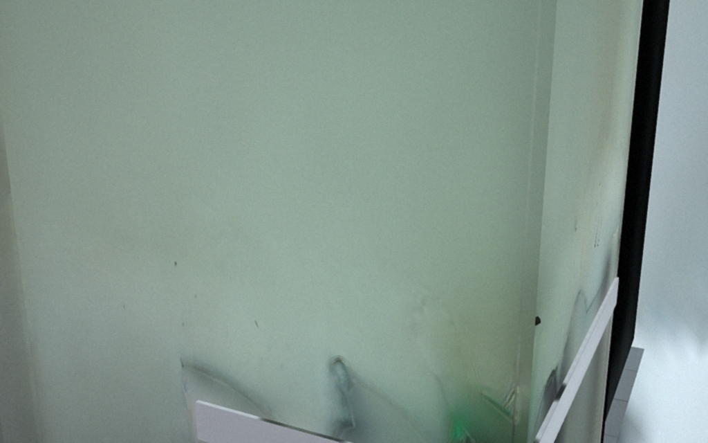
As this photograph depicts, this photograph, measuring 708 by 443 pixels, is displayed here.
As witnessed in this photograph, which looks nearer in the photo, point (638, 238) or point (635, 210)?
point (635, 210)

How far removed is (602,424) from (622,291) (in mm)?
780

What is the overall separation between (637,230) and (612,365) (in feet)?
1.981

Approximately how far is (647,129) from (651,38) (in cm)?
40.8

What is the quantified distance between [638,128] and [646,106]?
0.652 ft

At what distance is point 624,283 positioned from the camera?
2944 mm

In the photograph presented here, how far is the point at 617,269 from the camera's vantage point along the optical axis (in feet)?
7.031

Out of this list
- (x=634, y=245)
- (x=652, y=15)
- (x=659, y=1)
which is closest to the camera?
(x=652, y=15)

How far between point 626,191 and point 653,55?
1.019m

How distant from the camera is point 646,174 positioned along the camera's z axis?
3204 millimetres

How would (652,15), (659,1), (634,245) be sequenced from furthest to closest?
(634,245), (659,1), (652,15)

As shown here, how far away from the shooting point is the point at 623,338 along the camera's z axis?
10.474 feet

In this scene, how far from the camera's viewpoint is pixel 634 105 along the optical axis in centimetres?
203.2

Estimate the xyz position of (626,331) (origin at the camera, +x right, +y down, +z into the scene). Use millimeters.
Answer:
(1172, 475, 3240)

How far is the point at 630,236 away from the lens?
2.943 meters

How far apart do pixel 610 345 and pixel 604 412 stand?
222mm

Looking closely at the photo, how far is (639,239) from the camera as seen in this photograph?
330.5 centimetres

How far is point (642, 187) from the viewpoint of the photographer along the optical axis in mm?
3139

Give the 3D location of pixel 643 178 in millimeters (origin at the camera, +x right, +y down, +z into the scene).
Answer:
(1200, -176, 3120)

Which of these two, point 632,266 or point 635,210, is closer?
point 635,210

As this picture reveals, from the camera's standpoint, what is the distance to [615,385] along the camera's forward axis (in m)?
3.111

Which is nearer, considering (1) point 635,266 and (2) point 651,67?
(2) point 651,67

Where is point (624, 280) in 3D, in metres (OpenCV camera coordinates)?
(1.055, 0.230, 2.931)
